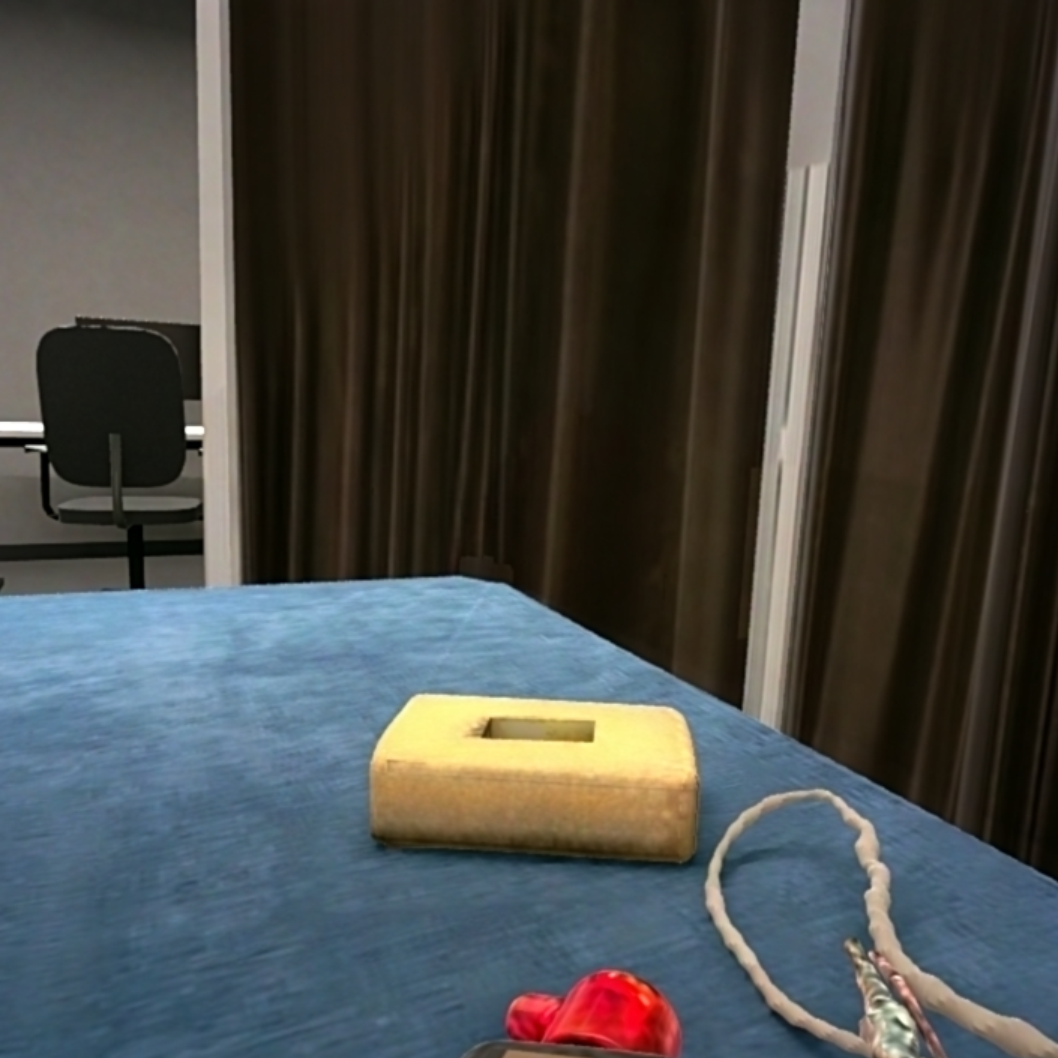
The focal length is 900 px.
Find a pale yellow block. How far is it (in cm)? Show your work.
Position in the image: (456, 743)
Endpoints: (369, 769), (700, 785)
Size in pixels = √((700 − 369)² + (785 − 769)²) = 331 px
True size ≈ 10.5 cm
Depth = focal length × true size / size in pixels = 900 × 10.5 / 331 = 28.5 cm
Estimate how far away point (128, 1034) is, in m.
0.202
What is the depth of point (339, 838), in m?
0.297
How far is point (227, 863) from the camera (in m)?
0.278
